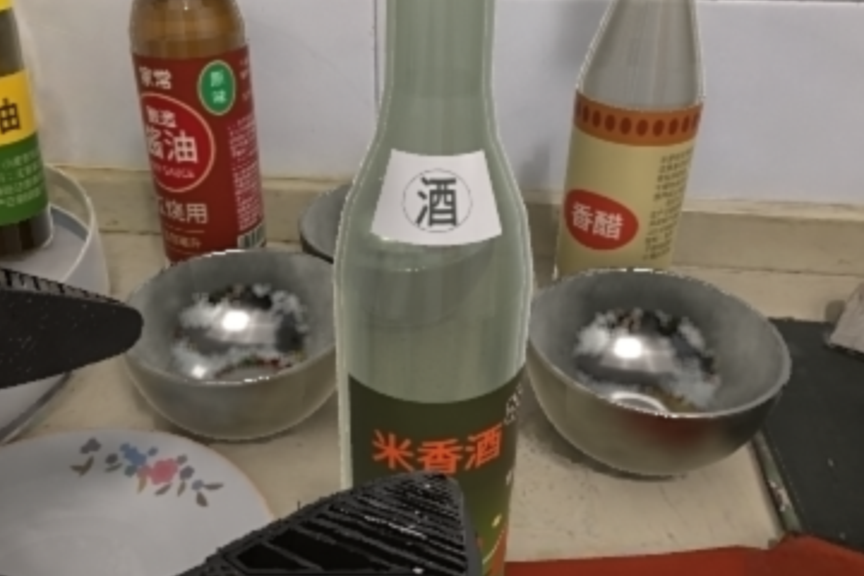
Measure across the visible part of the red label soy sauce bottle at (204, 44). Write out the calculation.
Actual span ≈ 5.8 cm
Edges: (132, 57), (246, 38)
Span in the image = √((246 - 132)² + (57 - 38)²) = 116 px
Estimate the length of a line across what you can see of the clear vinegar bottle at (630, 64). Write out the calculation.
Actual span ≈ 5.5 cm
Edges: (586, 59), (702, 74)
Span in the image = √((702 - 586)² + (74 - 59)²) = 117 px
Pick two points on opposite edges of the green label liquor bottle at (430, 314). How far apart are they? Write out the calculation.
Actual span ≈ 5.4 cm
Edges: (334, 314), (530, 314)
Span in the image = 530 - 334 = 196 px
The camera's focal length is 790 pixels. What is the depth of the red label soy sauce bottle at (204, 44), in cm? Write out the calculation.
Distance from the camera = focal length × actual span / span in the image = 790 × 5.8 / 116 = 39.5 cm
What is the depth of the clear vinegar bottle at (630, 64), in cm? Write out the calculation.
Distance from the camera = focal length × actual span / span in the image = 790 × 5.5 / 117 = 37.1 cm
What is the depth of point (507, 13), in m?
0.46
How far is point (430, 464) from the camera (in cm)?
22.2
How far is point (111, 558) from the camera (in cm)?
30.5
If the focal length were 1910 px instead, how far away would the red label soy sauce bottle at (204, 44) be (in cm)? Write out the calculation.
Distance from the camera = focal length × actual span / span in the image = 1910 × 5.8 / 116 = 95.5 cm
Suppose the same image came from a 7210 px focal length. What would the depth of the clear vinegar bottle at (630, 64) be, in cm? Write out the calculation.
Distance from the camera = focal length × actual span / span in the image = 7210 × 5.5 / 117 = 338.9 cm
